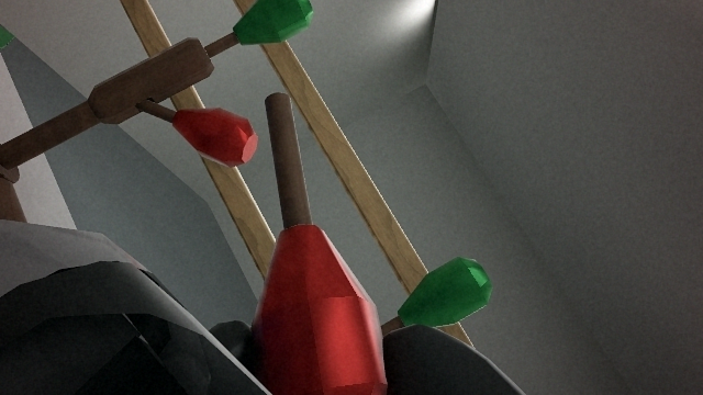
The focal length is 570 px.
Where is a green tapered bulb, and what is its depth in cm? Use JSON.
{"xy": [453, 304], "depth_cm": 15.0}
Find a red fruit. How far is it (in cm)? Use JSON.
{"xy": [342, 348], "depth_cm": 6.4}
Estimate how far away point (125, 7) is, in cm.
24.0
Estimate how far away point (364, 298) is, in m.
0.07
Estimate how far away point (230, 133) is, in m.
0.17
